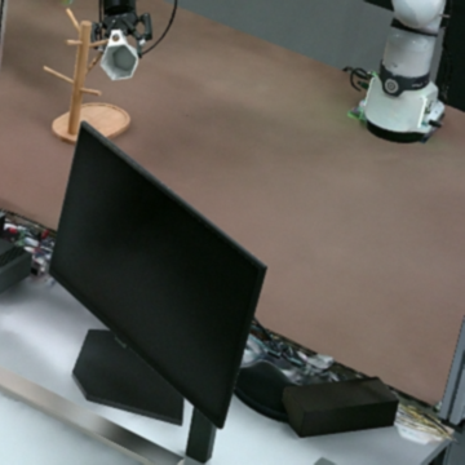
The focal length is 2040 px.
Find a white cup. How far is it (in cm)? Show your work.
Position in the image: (111, 61)
Endpoints: (113, 80), (126, 42)
Apparent span = sqrt((126 - 113)**2 + (80 - 42)**2) = 40 px
Physical span ~ 9.1 cm
Distance = focal length * physical span / apparent span = 2040 * 9.1 / 40 = 464.1 cm
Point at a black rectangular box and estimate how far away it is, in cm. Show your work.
Position in the image: (315, 399)
Endpoints: (287, 413), (398, 399)
Apparent span = sqrt((398 - 287)**2 + (413 - 399)**2) = 112 px
Physical span ~ 21.3 cm
Distance = focal length * physical span / apparent span = 2040 * 21.3 / 112 = 388.0 cm
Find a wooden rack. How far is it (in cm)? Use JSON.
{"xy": [96, 113], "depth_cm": 479.7}
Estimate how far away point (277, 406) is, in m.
3.835
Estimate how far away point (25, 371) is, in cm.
388.9
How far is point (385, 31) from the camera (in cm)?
566.6
